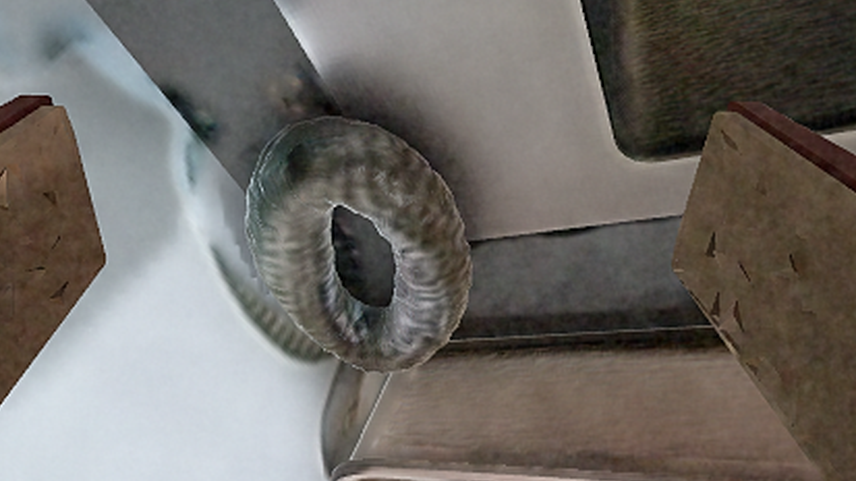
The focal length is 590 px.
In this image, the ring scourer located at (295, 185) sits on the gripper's left.
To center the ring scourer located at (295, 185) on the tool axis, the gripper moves 3 cm left and 4 cm down.
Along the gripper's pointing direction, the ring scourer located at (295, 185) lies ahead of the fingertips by 8 cm.
